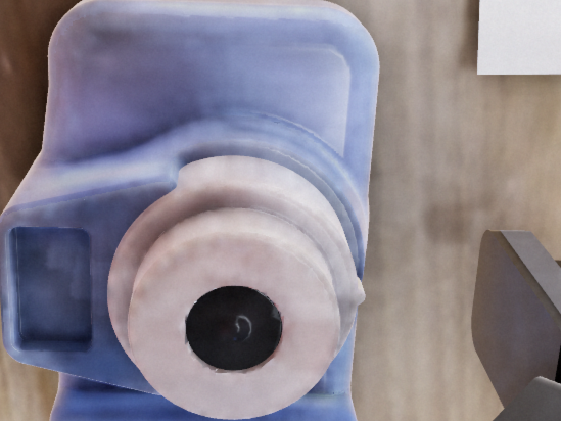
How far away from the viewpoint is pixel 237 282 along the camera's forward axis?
0.371ft

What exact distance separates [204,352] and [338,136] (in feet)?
0.13

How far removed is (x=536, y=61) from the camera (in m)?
0.15

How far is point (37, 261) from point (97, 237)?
11mm

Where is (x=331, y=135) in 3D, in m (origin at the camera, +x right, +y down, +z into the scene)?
(0.008, -0.011, 0.135)

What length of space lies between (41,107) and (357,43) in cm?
5.8

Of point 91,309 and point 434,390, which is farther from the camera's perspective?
point 434,390

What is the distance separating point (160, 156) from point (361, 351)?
0.225 feet

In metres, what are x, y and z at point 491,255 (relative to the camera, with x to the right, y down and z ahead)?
(0.034, 0.007, 0.144)

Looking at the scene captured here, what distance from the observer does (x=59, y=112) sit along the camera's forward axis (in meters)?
0.13

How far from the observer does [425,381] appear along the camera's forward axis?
0.18m

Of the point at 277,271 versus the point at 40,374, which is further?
the point at 40,374

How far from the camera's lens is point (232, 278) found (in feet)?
0.37

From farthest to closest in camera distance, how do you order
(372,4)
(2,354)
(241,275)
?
(2,354)
(372,4)
(241,275)

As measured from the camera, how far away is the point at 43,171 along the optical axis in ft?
0.43

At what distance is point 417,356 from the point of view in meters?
0.18

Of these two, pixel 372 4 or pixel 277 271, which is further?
pixel 372 4

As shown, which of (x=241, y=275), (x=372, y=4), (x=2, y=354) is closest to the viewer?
(x=241, y=275)

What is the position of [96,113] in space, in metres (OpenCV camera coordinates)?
(-0.028, -0.015, 0.132)

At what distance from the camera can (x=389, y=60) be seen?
154 mm

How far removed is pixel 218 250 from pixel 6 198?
64mm

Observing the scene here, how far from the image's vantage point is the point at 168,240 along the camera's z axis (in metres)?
0.12
